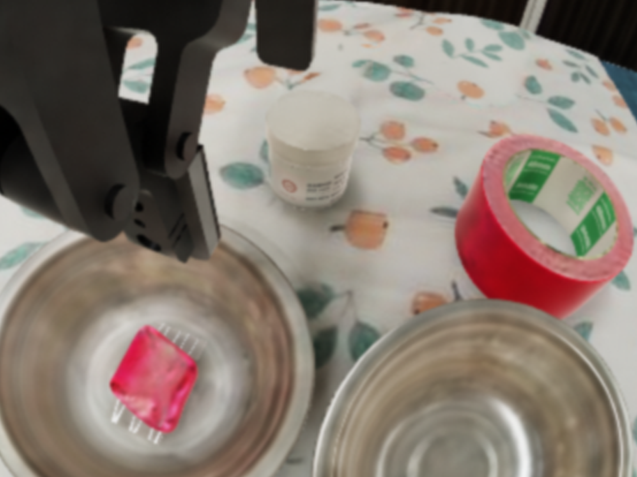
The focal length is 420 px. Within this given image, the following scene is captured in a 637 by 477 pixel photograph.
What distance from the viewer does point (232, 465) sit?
0.444ft

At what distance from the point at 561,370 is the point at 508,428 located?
0.039 m

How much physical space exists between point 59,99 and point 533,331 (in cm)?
18.4

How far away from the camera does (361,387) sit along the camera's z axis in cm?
14.4

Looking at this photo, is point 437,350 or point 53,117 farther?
point 437,350

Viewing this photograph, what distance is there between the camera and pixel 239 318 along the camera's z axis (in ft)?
0.607

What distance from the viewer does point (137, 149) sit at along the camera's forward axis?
0.061 meters

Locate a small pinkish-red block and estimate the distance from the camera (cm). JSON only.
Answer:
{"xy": [151, 400], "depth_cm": 16.2}

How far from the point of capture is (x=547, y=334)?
16.1 centimetres

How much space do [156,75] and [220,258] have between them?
0.126m

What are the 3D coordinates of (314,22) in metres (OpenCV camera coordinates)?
(0.000, -0.076, 0.134)

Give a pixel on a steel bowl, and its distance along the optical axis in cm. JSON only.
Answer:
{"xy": [87, 295], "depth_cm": 17.7}

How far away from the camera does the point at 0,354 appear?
0.132m

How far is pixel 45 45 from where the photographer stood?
30 mm

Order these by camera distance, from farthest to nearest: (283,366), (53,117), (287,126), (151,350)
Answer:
1. (287,126)
2. (151,350)
3. (283,366)
4. (53,117)

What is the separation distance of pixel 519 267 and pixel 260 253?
4.83 inches

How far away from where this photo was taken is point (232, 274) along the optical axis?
177 mm

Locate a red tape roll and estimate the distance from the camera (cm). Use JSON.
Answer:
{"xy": [522, 265], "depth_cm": 18.6}

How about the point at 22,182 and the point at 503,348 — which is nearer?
the point at 22,182

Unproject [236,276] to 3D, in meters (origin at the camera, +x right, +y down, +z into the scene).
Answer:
(-0.035, 0.017, 0.177)

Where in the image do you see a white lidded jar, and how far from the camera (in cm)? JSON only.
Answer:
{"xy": [321, 189], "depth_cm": 22.7}
